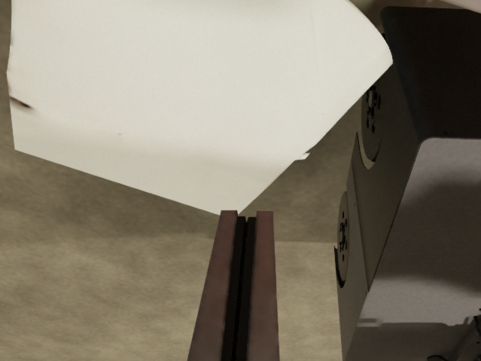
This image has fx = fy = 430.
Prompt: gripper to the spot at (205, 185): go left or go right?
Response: left

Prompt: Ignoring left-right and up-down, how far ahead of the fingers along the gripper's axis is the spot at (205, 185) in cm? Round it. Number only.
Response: 28

